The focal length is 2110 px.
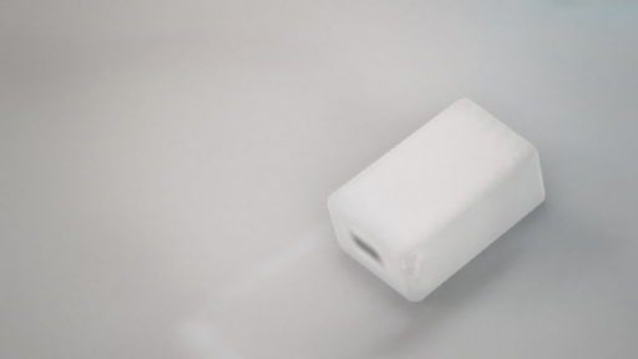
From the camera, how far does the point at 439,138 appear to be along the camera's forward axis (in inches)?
23.79

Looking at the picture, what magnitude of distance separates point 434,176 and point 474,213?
0.016 meters

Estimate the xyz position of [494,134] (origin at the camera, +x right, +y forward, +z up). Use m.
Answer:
(0.050, 0.601, 0.013)

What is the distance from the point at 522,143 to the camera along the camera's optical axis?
0.597 m

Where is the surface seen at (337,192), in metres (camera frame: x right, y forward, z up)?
(0.005, 0.599, -0.004)

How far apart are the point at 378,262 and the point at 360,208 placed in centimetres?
1.6

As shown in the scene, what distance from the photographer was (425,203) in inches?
23.23

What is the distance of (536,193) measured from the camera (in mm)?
606

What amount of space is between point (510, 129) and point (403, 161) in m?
0.032

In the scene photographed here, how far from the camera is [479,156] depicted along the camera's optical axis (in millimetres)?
597

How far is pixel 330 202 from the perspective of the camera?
0.598m

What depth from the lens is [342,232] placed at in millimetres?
604

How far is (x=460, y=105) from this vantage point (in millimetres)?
611

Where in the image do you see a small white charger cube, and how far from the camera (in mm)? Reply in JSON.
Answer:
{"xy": [476, 187], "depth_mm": 590}

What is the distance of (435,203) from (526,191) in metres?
0.030
